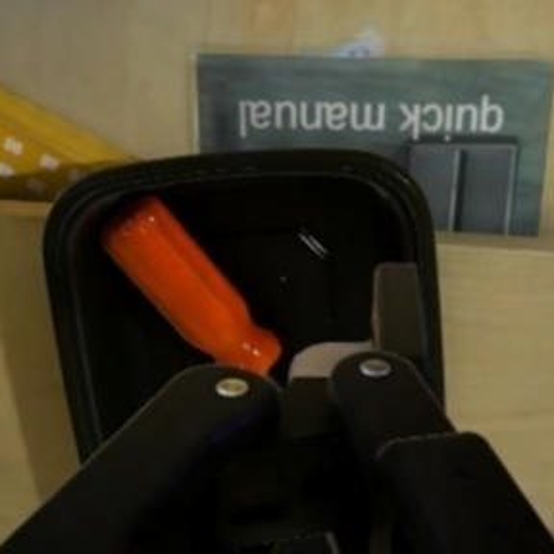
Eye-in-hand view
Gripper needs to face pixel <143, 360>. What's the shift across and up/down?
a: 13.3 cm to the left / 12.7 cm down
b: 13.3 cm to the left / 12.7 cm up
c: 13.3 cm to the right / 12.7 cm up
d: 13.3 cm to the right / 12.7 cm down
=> a
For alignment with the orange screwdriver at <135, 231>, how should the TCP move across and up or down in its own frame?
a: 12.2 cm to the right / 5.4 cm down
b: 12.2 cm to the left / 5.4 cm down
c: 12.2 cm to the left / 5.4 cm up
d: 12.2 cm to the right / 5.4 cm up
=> b
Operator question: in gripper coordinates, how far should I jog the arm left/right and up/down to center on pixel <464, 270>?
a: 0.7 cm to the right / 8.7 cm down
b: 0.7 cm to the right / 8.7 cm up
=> a
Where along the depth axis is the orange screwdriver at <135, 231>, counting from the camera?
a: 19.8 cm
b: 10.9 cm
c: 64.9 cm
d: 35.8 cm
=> d
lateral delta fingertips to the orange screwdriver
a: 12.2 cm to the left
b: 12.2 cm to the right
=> a
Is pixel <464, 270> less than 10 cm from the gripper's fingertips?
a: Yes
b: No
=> b
